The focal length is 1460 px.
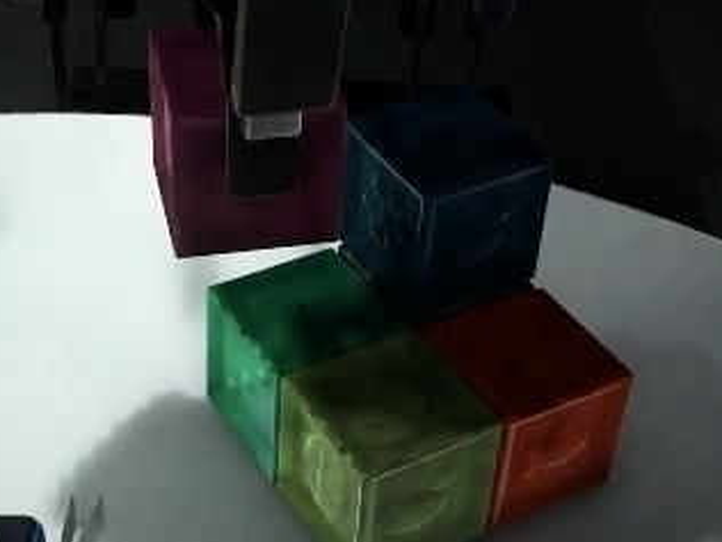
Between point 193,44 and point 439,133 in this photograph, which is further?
point 439,133

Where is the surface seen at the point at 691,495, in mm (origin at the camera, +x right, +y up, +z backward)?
(119, -81, -536)

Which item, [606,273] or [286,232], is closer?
[286,232]

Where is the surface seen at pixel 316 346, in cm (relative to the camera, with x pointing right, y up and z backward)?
(-1.6, -2.6, -51.0)

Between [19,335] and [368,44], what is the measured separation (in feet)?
5.689

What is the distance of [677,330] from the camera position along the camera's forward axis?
0.609 meters

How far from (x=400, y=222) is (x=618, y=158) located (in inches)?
62.26

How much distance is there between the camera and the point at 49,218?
643 mm

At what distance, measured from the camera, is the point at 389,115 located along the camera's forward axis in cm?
52.6

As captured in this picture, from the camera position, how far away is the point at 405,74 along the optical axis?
7.222 ft

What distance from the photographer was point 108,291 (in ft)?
1.986

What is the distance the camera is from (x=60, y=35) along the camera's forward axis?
0.828 meters

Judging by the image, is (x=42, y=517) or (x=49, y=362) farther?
(x=49, y=362)

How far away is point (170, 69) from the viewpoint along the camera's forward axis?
449 millimetres

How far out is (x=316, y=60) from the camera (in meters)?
0.386

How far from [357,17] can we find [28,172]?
1.709 metres

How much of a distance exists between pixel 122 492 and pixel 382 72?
5.681 feet
